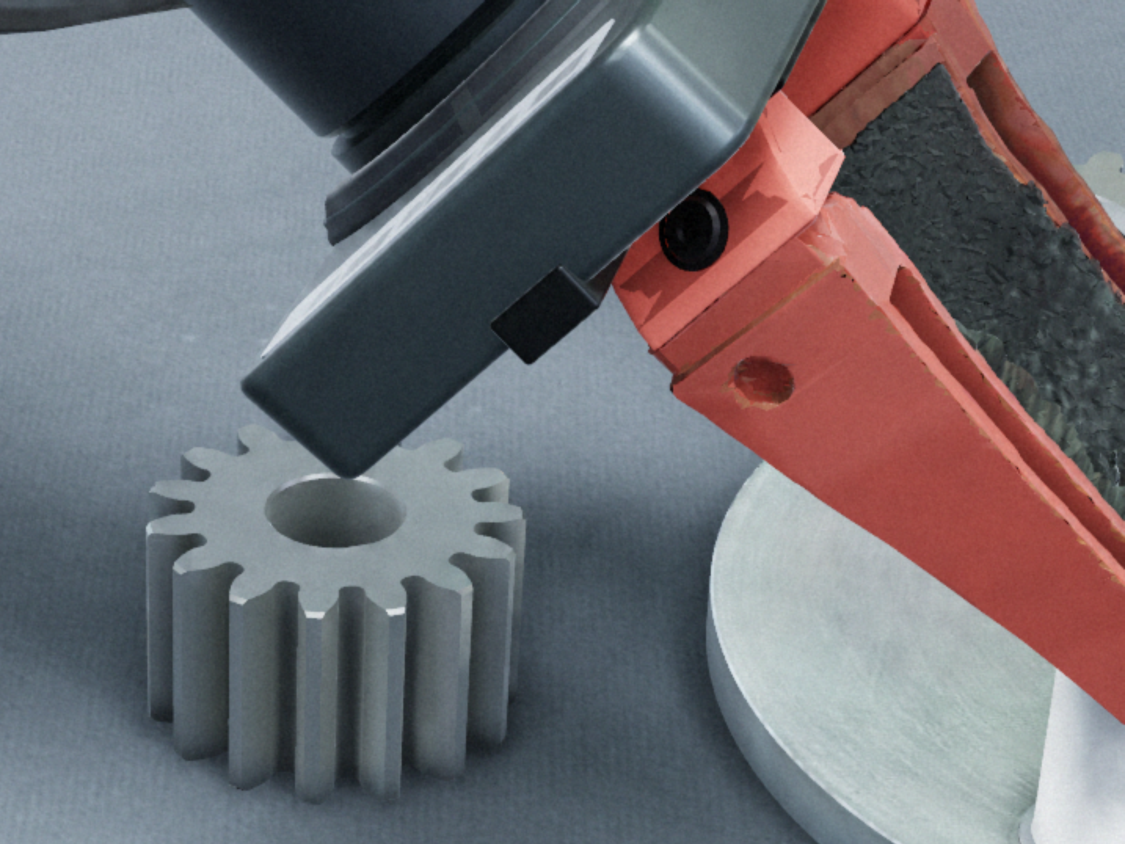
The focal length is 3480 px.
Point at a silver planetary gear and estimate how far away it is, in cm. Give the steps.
Pixel: (291, 656)
Edges: (147, 606), (520, 627)
Apparent size = √((520 - 147)² + (627 - 606)²) = 374 px
Actual size ≈ 4.1 cm
Distance from the camera = focal length · actual size / apparent size = 3480 · 4.1 / 374 = 38.1 cm
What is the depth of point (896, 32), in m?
0.344
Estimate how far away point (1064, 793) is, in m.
0.356
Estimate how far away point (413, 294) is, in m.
0.289
